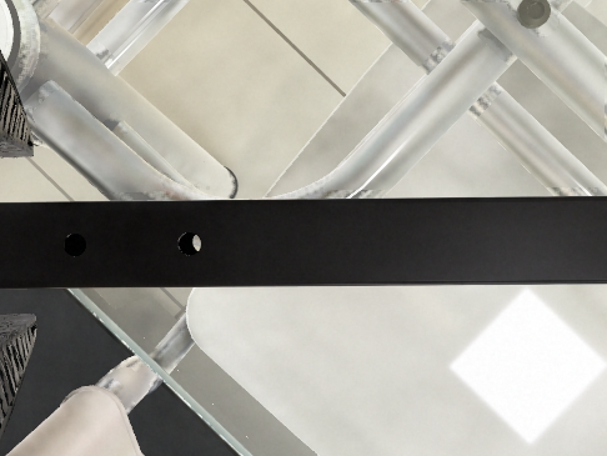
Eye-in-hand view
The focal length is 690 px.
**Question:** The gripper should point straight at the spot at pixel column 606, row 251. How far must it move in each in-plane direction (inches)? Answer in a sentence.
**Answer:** Slide 6.5 inches right and 0.2 inches down.

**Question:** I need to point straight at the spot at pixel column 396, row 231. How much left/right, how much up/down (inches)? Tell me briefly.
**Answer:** Approximately 4.1 inches right and 0.0 inches up.

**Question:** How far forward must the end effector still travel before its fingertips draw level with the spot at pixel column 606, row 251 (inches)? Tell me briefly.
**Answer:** Around 0.5 inches to go.

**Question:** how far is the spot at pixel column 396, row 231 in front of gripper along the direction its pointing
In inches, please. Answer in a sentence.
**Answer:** I'd say 0.4 inches.

